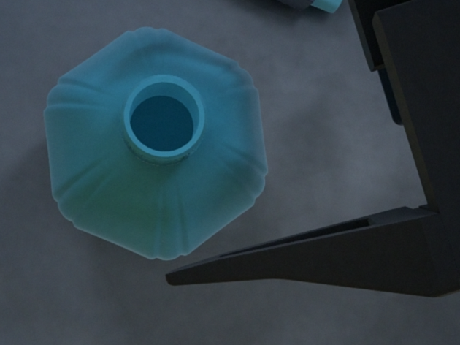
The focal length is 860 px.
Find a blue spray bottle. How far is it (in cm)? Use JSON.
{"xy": [147, 188], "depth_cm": 26.5}
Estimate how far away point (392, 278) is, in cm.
21.1
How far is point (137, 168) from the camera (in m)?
0.260
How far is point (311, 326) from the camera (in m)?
0.392
